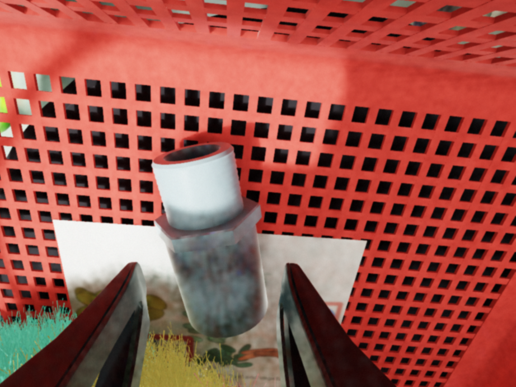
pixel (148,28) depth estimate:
3 inches
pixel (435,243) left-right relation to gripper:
Right
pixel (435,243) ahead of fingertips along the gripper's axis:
1 inch
